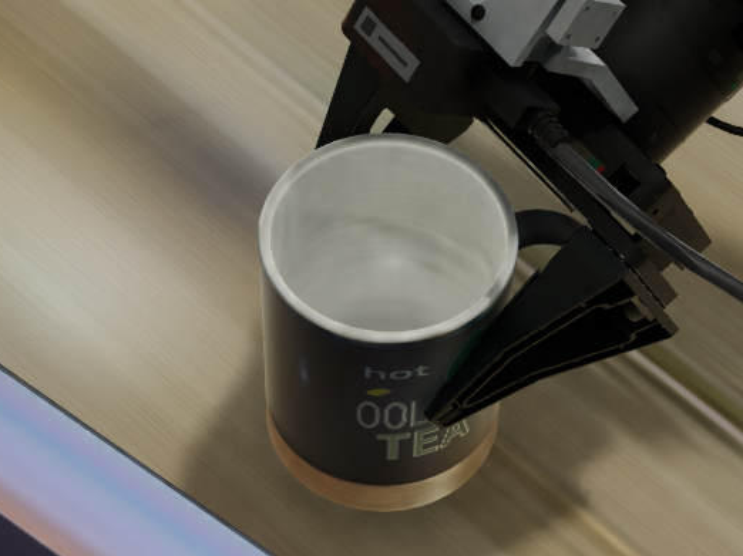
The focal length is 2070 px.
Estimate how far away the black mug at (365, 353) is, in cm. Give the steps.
True span ≈ 12.5 cm
Edges: (310, 489), (451, 147)
Span in pixels = √((451 - 310)² + (489 - 147)²) = 370 px
Distance = focal length · true span / span in pixels = 2070 · 12.5 / 370 = 69.9 cm
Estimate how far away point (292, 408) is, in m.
0.655
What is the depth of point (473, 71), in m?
0.566
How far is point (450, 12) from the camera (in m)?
0.573
